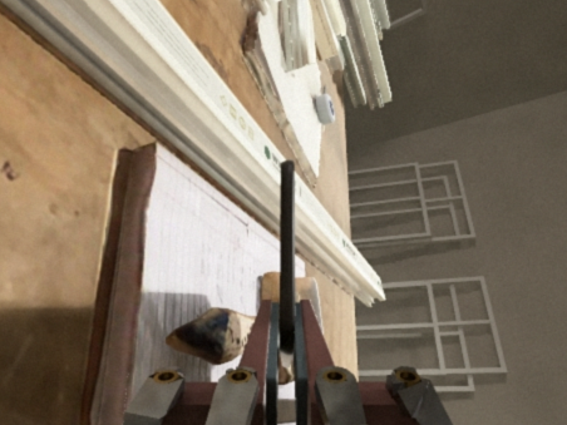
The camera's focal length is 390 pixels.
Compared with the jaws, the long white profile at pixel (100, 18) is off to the left.
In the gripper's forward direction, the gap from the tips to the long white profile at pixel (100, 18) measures 0.121 m.
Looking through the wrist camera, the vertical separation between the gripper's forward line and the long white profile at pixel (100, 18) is 0.153 m up.
